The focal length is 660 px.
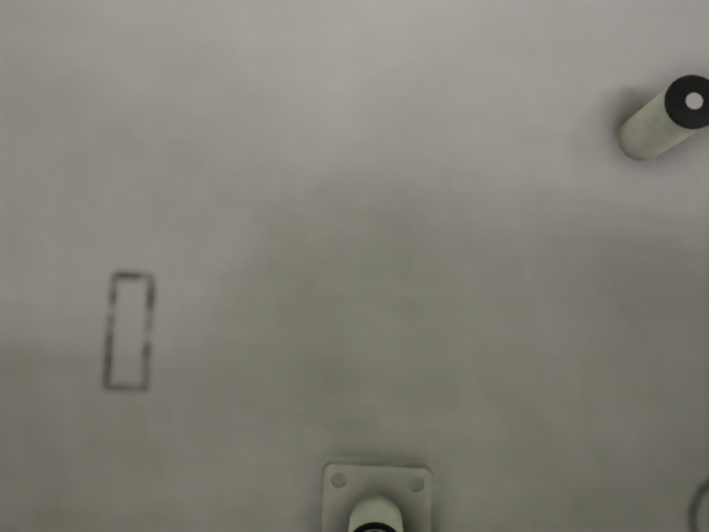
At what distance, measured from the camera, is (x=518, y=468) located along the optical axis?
0.352 feet

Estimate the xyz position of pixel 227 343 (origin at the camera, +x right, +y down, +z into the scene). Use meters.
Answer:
(-0.021, 0.013, 0.111)

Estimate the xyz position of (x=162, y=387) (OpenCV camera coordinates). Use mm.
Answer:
(-32, 20, 111)

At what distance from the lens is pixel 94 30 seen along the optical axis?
0.382 ft

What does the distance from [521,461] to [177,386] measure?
58 millimetres

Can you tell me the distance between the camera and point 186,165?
11.4 cm

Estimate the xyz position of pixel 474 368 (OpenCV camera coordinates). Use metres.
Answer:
(0.020, 0.017, 0.109)

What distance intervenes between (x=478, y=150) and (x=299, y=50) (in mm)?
35

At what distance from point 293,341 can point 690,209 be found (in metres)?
0.07

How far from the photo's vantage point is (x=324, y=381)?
0.11m

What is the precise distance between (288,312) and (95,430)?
0.123ft

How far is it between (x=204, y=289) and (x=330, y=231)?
2.3 centimetres

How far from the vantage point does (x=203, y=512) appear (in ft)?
0.36

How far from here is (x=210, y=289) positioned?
0.11 meters

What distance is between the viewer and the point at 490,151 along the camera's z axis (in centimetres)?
11.2

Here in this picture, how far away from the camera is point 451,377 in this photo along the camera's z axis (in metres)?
0.11

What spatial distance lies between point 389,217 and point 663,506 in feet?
0.21

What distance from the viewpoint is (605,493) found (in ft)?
0.35
